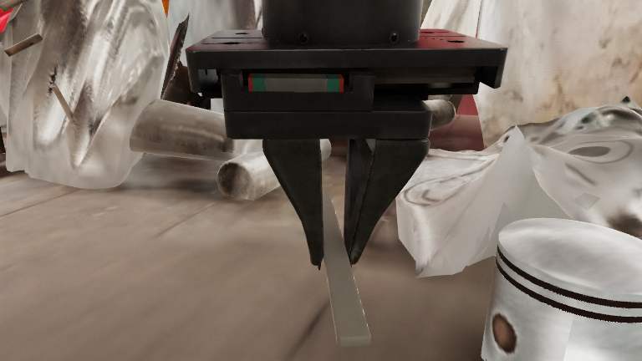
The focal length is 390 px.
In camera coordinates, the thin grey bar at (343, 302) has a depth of 0.14 m.
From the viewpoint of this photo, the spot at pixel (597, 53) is 0.49 m away.
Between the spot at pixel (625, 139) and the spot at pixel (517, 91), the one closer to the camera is the spot at pixel (625, 139).
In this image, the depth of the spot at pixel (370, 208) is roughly 0.15 m.
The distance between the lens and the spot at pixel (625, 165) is 0.29 m.
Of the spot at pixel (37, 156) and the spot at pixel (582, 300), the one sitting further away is the spot at pixel (37, 156).
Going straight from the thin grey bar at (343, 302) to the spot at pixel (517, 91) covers 0.49 m.
